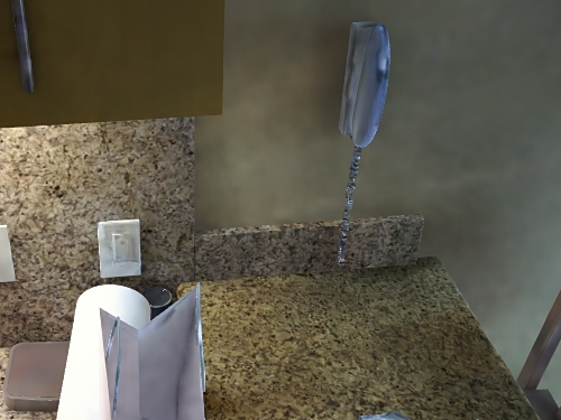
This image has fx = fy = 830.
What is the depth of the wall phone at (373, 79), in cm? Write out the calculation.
Actual size: about 19.8 cm
Edges: (361, 147), (384, 24)
Size in pixels = sqrt((384 - 361)^2 + (147 - 24)^2) = 125 px
Depth = focal length * actual size / size in pixels = 830 * 19.8 / 125 = 131.5 cm
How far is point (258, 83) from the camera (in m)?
1.330
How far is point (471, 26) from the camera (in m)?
1.320
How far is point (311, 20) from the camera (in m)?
1.281
